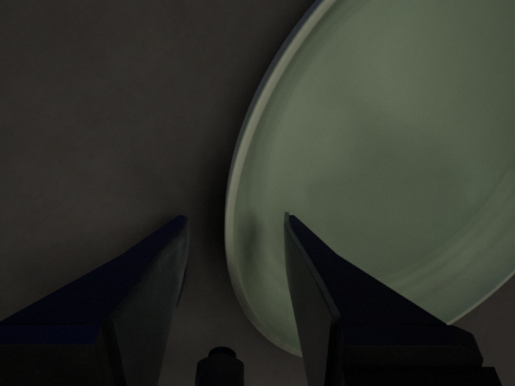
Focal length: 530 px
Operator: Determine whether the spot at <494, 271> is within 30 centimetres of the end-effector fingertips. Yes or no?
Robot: yes
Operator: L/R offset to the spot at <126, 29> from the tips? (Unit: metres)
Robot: left: 0.030 metres
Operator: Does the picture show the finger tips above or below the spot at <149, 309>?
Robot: above
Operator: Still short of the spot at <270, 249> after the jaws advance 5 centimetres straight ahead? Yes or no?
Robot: no
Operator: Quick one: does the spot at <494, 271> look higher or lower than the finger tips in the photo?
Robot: lower
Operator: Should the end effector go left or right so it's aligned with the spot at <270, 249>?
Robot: right
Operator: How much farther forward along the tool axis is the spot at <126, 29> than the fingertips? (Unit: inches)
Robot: about 0.3 inches
